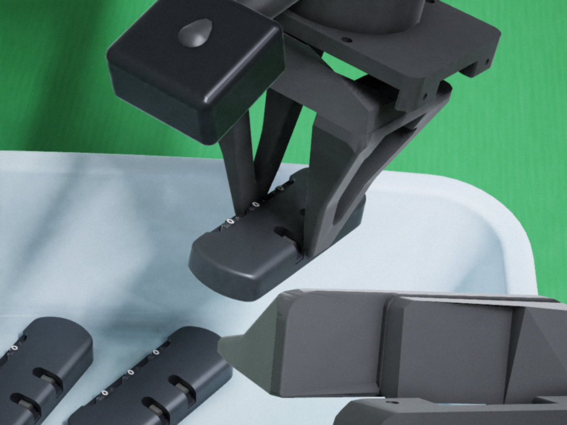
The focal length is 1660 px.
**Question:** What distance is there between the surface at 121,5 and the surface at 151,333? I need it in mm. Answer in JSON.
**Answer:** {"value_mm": 264}

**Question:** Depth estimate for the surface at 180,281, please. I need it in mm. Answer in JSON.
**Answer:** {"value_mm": 753}

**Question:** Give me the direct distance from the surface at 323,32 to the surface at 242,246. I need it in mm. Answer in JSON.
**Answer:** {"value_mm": 96}

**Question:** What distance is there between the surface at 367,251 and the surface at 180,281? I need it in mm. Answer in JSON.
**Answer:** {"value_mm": 86}

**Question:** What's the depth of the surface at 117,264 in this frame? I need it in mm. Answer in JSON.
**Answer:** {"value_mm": 747}

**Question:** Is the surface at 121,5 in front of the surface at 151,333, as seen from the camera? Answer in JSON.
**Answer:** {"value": false}

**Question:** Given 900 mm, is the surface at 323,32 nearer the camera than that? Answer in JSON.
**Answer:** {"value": true}

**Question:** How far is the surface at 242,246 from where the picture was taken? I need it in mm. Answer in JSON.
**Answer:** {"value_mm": 619}

